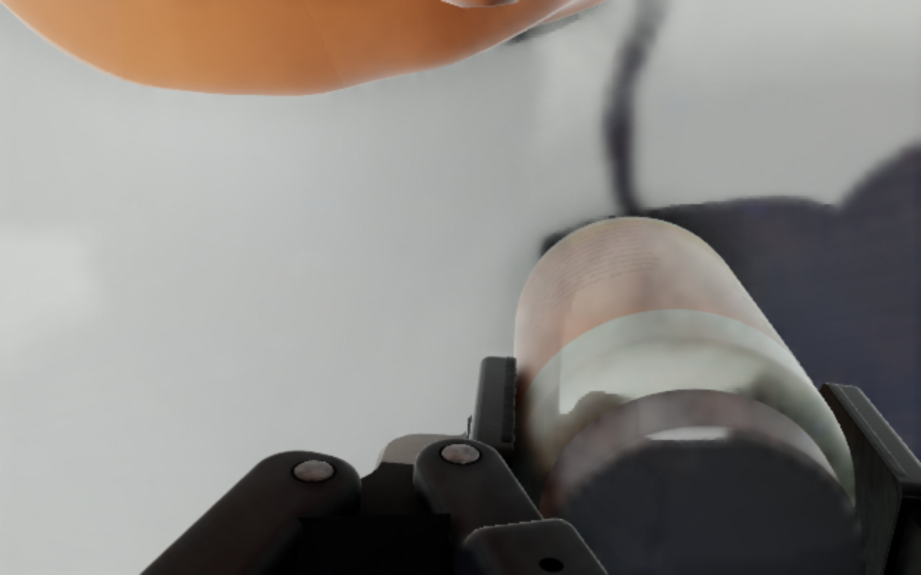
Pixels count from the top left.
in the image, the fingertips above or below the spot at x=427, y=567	Above.
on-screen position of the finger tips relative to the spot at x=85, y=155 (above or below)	Below.
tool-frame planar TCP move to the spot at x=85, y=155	Left: 5.0 inches; up: 1.5 inches.
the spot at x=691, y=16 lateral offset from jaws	Right: 0.3 inches.
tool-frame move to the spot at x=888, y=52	Right: 1.9 inches; up: 2.4 inches; forward: 1.8 inches.
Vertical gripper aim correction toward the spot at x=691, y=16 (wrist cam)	Up.
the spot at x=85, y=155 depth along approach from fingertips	1.8 inches.
